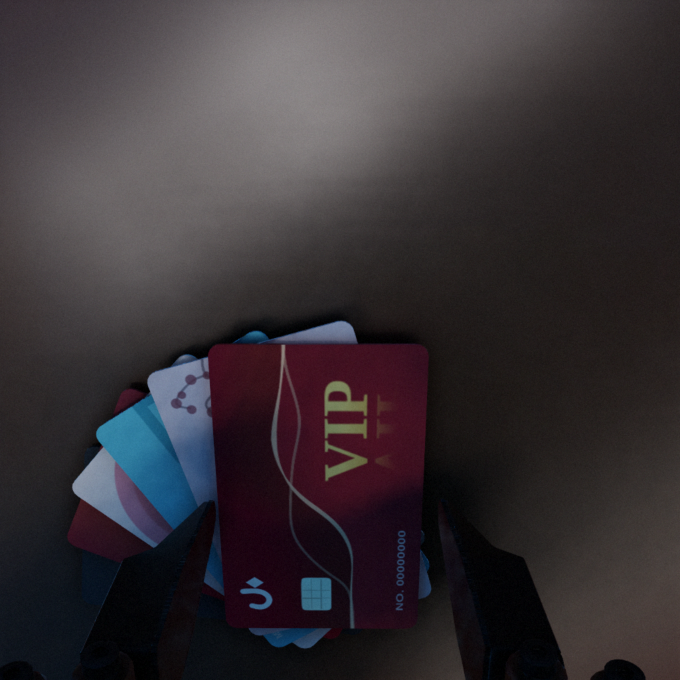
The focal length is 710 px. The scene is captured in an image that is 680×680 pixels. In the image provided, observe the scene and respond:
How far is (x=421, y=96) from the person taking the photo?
0.552ft

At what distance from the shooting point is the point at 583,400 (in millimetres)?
194

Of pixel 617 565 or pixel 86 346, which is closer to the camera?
pixel 86 346

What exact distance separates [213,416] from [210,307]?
29mm

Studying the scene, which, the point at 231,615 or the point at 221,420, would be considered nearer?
the point at 221,420

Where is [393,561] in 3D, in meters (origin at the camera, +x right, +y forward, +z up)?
(0.015, 0.194, -0.060)

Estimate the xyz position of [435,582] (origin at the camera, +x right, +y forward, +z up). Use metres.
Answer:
(0.029, 0.215, -0.073)

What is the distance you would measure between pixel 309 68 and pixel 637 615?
0.18 metres

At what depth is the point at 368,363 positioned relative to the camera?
17.5cm

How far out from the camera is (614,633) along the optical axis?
221 mm

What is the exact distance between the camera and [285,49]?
0.17 metres

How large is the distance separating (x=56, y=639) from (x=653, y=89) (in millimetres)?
230

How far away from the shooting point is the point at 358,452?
0.18 meters

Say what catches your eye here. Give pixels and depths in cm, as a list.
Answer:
- red vip card (316, 487): 18.7 cm

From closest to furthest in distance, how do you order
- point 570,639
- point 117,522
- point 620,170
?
point 620,170 → point 117,522 → point 570,639

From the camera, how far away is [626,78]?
0.546 ft

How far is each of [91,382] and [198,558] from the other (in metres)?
0.06

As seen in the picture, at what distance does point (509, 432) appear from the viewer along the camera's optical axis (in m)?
0.20
